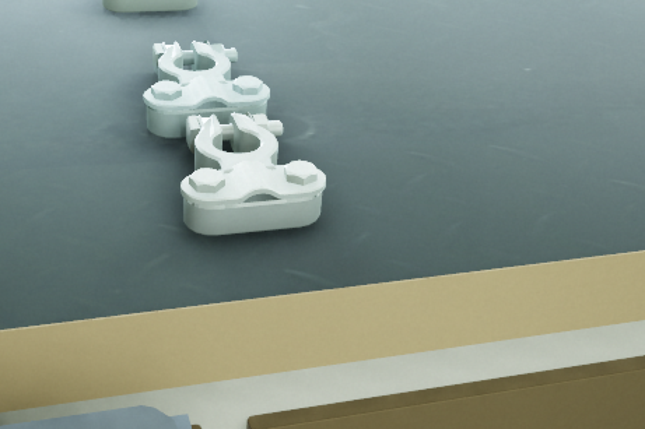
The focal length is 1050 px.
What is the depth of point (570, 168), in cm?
38.9
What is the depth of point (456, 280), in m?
0.327
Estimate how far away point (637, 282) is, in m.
0.350
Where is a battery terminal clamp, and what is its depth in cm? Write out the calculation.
Position in the image: (214, 201)
Edge pixels: (187, 176), (316, 168)
Size in pixels = √((316 − 187)² + (176 − 168)²) = 129 px
Actual size ≈ 4.2 cm
Distance = focal length × actual size / size in pixels = 1050 × 4.2 / 129 = 34.2 cm
